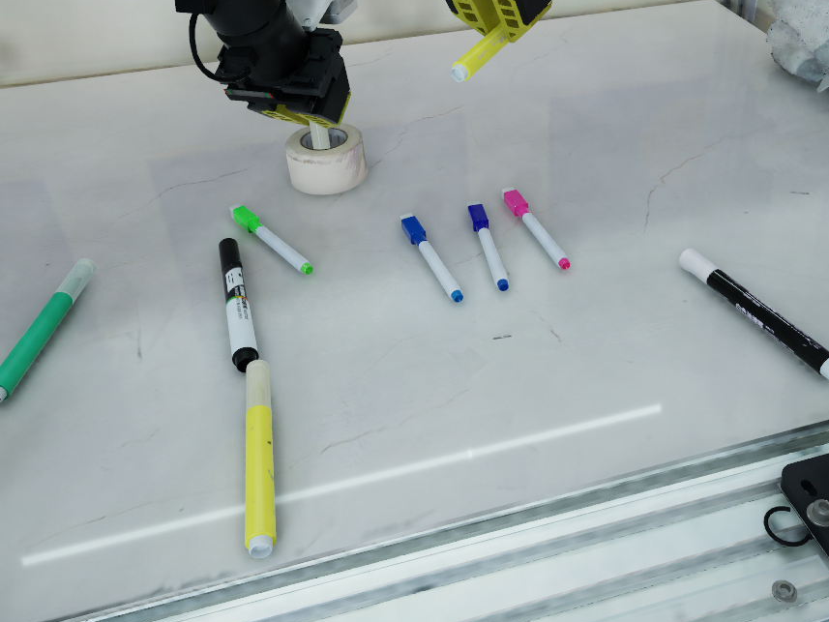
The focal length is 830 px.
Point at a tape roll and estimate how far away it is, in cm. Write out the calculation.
Position in the image: (310, 178)
Endpoints: (288, 163), (365, 155)
Span in the image = √((365 - 288)² + (163 - 155)²) = 77 px
True span ≈ 6.8 cm
Distance from the camera = focal length × true span / span in the image = 830 × 6.8 / 77 = 73.3 cm
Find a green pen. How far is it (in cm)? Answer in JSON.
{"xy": [50, 315], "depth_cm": 58.7}
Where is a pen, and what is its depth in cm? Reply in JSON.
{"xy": [242, 351], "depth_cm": 54.7}
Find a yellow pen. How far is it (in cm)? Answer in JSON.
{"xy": [263, 469], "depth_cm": 46.6}
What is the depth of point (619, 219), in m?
0.69
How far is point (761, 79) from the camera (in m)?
0.92
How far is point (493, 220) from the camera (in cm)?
69.9
